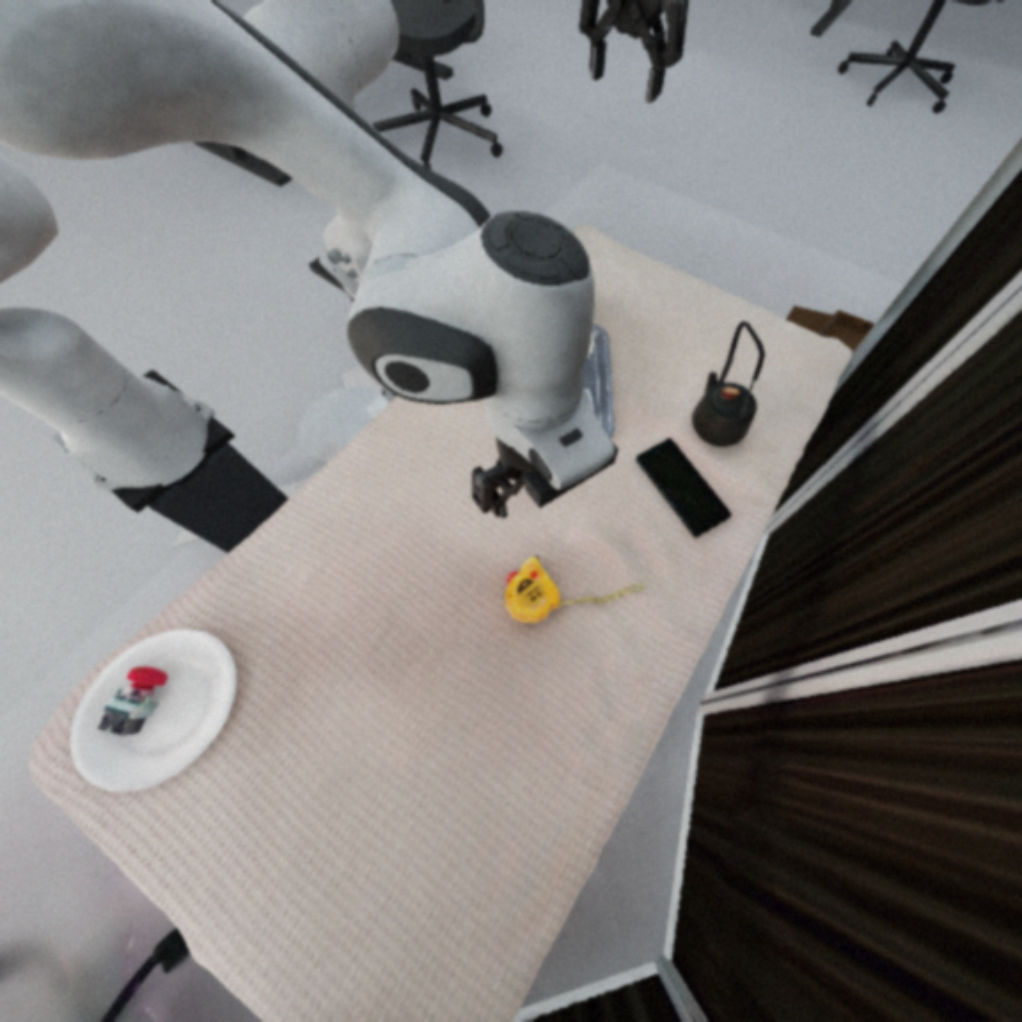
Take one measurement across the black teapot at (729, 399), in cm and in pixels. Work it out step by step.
True span ≈ 18.0 cm
Edge pixels: (710, 445), (757, 335)
Span in the image = √((757 - 710)² + (445 - 335)²) = 120 px
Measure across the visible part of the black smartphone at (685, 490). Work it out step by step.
True span ≈ 16.0 cm
Edge pixels: (652, 447), (714, 528)
Span in the image = √((714 - 652)² + (528 - 447)²) = 102 px
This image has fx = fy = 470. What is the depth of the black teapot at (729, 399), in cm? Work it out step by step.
Distance = focal length × true span / span in the image = 470 × 18.0 / 120 = 70.5 cm
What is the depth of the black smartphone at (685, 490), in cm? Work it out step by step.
Distance = focal length × true span / span in the image = 470 × 16.0 / 102 = 73.7 cm
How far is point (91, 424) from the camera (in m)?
0.593
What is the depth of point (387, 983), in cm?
47.9
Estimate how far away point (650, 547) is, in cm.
69.1
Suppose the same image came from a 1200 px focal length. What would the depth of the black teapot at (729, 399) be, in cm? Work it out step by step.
Distance = focal length × true span / span in the image = 1200 × 18.0 / 120 = 180.0 cm
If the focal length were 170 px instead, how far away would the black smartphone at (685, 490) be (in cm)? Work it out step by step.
Distance = focal length × true span / span in the image = 170 × 16.0 / 102 = 26.7 cm
